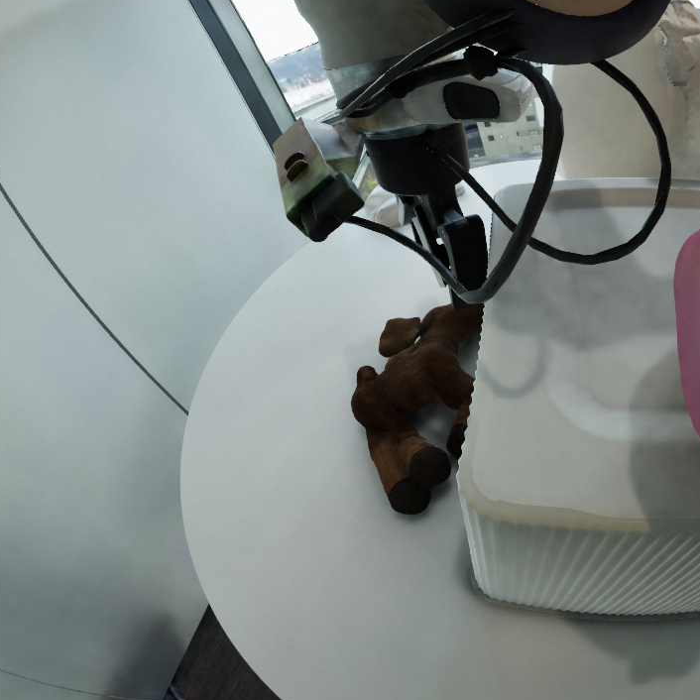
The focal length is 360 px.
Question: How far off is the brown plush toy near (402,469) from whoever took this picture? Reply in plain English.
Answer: The brown plush toy near (402,469) sits about 26.4 centimeters away.

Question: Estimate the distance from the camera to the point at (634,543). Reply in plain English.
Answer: The point at (634,543) sits about 7.8 centimeters away.

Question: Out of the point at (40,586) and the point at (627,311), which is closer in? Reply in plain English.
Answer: The point at (627,311) is nearer.

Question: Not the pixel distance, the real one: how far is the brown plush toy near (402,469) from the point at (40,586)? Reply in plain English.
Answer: I get 100.7 centimeters.

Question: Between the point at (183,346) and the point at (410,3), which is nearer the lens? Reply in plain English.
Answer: The point at (410,3) is closer to the camera.

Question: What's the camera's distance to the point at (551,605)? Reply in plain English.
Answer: About 15.8 centimeters.

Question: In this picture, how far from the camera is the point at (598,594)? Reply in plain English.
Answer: Depth: 12.1 centimeters.

